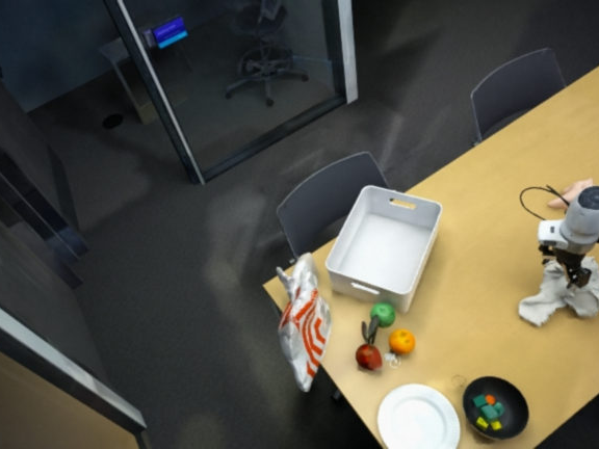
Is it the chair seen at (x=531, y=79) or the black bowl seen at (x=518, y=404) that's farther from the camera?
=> The more distant is the chair.
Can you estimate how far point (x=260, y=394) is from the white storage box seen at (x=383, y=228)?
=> My estimate is 1.24 meters.
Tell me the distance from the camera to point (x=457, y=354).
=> The depth is 1.55 meters.
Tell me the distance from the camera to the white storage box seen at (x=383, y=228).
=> I'd estimate 1.87 meters.
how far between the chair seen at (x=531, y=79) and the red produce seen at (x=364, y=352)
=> Estimated: 1.47 meters.
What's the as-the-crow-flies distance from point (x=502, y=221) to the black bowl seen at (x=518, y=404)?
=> Around 0.67 meters.
